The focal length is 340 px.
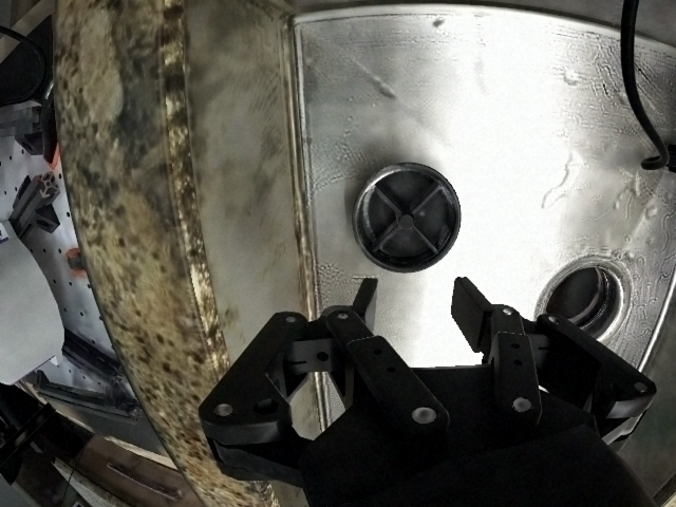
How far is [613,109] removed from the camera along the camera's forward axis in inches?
7.67

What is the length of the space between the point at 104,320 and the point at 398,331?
24.9 cm

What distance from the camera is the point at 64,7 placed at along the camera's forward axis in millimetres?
107

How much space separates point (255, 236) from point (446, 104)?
0.17 meters

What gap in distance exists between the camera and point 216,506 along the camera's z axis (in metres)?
0.26

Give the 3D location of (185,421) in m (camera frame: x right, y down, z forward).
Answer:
(-0.106, 0.117, 0.200)

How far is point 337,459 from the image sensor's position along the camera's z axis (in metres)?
0.07

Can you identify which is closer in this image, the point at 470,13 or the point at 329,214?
the point at 470,13

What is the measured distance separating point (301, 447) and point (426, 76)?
246 mm

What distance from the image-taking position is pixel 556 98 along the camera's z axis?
0.677 ft

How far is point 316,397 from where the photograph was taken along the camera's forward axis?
0.36m

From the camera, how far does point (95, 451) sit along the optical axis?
583mm

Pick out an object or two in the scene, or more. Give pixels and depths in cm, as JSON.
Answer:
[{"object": "black power cord", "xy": [627, 56], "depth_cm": 8.6}, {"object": "sink stopper", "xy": [407, 227], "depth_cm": 24.4}]

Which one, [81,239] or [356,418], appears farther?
[81,239]

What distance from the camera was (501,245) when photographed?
26.4 centimetres

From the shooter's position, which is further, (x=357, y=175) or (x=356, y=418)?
(x=357, y=175)

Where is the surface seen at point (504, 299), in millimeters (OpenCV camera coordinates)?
(151, 42, 281)

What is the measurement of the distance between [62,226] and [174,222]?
25.4 cm
